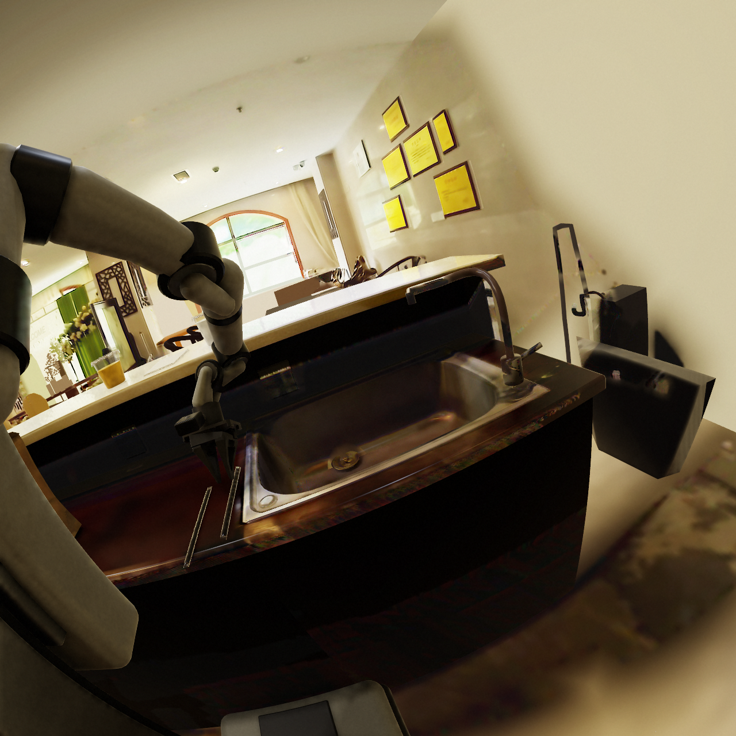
- Give me the depth of pixel x=697, y=409. Use a full sentence.
- Pixel x=697, y=409 appears at a camera distance of 92.5 centimeters.
- Give me the depth of the black box at x=659, y=422. Use a full sentence.
- The black box at x=659, y=422 appears at a camera distance of 101.5 centimeters.
- Give me the depth of the sink at x=428, y=386. Use a full sentence.
- The sink at x=428, y=386 appears at a camera distance of 100.2 centimeters.
- Give me the depth of pixel x=65, y=424. Use a full sentence.
- Pixel x=65, y=424 appears at a camera distance of 66.2 centimeters.
- Give me the depth of pixel x=287, y=413. Use a full sentence.
- Pixel x=287, y=413 appears at a camera distance of 91.7 centimeters.
- Give me the depth of pixel x=19, y=242. Use a full sentence.
- Pixel x=19, y=242 appears at a camera distance of 17.6 centimeters.
- When you look at this photo, can you tell me which of the two, pixel x=180, y=357 or pixel x=64, y=570, is positioned farther away from the camera that took it? Use a full sentence.
- Comparing pixel x=64, y=570 and pixel x=180, y=357, the more distant object is pixel x=180, y=357.
